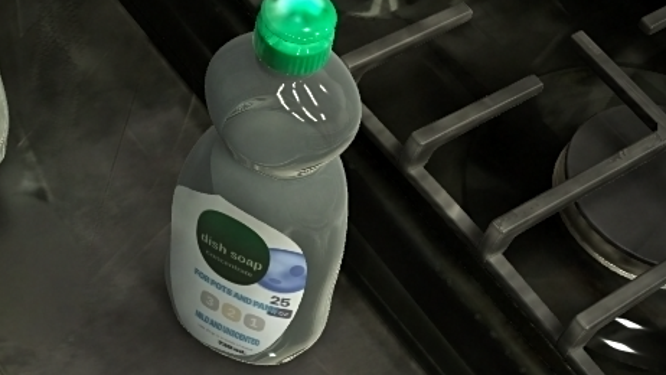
Input: Is the spot at (169, 39) or is the soap bottle at (268, 222) the farther one from the camera?
Output: Depth comparison of the spot at (169, 39) and the soap bottle at (268, 222): the farther is the spot at (169, 39).
Input: How far away does the spot at (395, 325) sit from the point where this was shot (inches)? Round it.
Output: The distance from the camera to the spot at (395, 325) is 27 inches.
Input: What is the depth value of the spot at (408, 15) (inches)? Round it.
Output: Judging by eye, the spot at (408, 15) is 29 inches from the camera.
